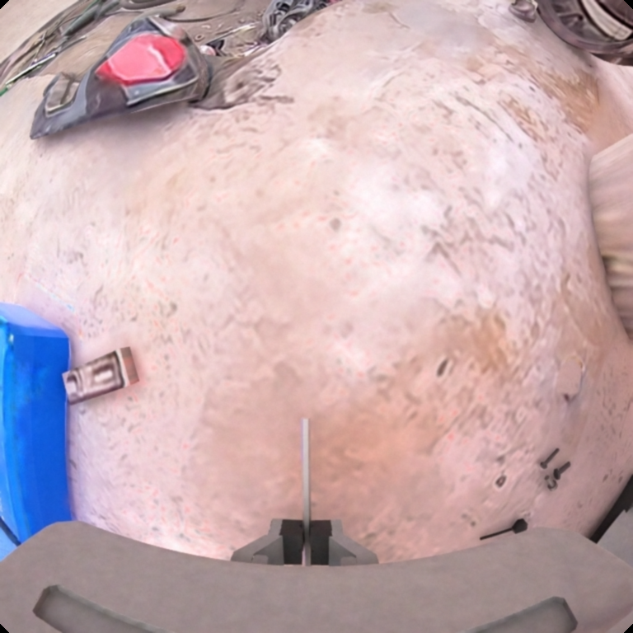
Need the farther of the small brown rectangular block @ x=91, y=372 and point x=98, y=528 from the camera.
small brown rectangular block @ x=91, y=372
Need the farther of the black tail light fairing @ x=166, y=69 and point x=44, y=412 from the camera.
black tail light fairing @ x=166, y=69
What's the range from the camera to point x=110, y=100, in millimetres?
194
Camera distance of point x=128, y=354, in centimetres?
17.6
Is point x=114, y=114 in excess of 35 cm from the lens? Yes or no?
No.
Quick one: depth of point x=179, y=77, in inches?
7.9
